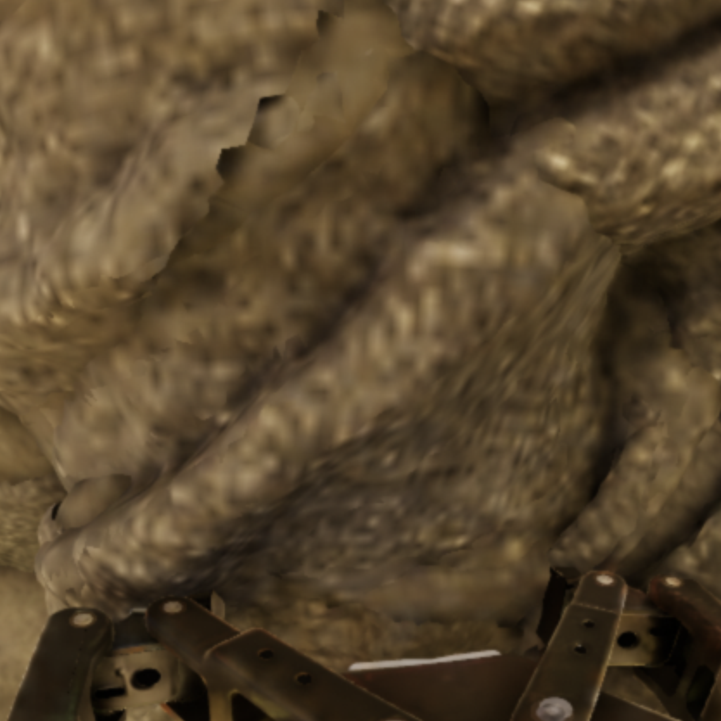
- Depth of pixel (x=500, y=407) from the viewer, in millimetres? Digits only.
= 105
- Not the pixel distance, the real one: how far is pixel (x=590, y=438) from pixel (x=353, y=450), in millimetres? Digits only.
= 77
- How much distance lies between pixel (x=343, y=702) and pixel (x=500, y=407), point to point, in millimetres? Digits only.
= 62
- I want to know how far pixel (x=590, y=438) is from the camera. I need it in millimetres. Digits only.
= 134
